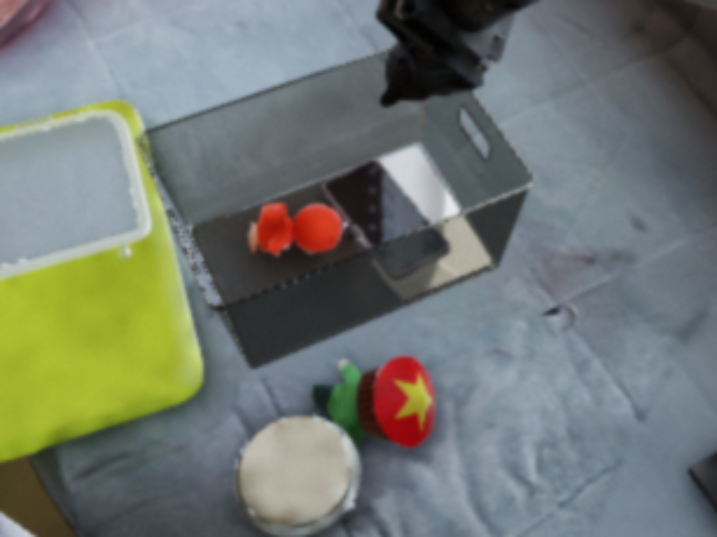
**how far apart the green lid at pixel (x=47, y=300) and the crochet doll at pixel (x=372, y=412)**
324 millimeters

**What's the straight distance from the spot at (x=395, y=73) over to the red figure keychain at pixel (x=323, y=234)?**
183 millimeters

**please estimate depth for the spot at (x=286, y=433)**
855 millimeters

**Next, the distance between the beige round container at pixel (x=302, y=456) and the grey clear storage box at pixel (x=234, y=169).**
297 millimeters

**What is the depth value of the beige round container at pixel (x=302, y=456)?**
841 millimeters

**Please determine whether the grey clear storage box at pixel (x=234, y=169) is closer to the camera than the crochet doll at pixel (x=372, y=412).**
no

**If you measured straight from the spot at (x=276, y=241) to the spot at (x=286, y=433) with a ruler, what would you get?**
193 millimeters

